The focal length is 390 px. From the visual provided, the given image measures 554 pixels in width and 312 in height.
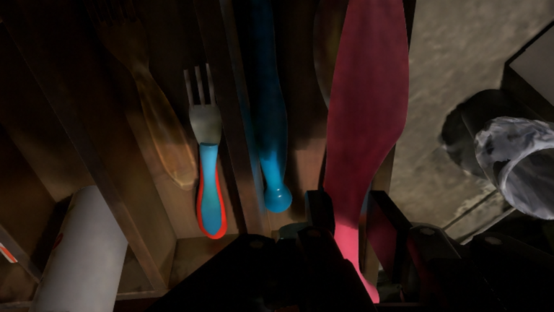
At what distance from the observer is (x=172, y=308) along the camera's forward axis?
0.091m

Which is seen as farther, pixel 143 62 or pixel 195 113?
pixel 195 113

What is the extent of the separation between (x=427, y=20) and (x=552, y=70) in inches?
11.11

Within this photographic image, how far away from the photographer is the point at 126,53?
191mm

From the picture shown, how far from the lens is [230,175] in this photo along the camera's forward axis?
0.830 ft

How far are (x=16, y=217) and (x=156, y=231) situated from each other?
7.9 centimetres

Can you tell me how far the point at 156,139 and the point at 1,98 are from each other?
8.2cm

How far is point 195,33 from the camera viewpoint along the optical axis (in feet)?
0.618

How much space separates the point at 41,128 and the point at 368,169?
0.185 metres

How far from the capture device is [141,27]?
0.602ft

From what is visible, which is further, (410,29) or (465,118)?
(465,118)

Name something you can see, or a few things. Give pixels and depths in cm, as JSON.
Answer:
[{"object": "trash can", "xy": [500, 157], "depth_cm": 84.9}, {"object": "blue plastic utensil", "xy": [272, 154], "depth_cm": 22.5}, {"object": "amber fork", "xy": [128, 40], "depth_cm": 18.7}]

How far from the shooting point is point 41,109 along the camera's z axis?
215 mm

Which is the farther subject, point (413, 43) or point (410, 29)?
point (413, 43)

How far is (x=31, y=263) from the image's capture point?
239 millimetres

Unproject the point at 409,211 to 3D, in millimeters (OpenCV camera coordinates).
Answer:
(440, 186, 1305)

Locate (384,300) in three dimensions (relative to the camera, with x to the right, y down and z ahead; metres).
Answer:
(0.451, 0.609, 1.655)

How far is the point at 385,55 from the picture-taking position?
12.1 cm
